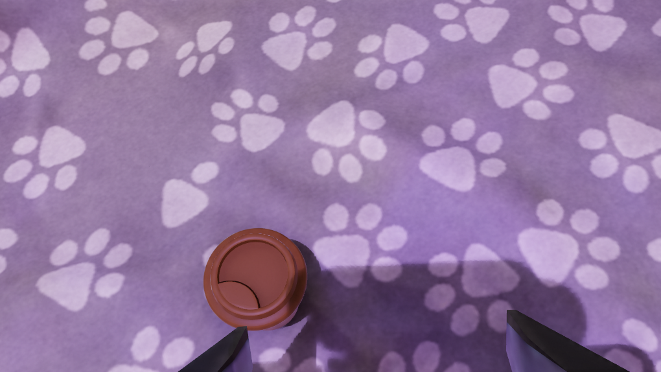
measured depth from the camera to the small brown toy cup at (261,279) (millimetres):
195
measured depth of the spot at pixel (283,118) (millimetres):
264
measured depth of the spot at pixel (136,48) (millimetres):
290
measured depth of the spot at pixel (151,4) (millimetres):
300
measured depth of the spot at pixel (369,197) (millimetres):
247
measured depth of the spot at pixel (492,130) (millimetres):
256
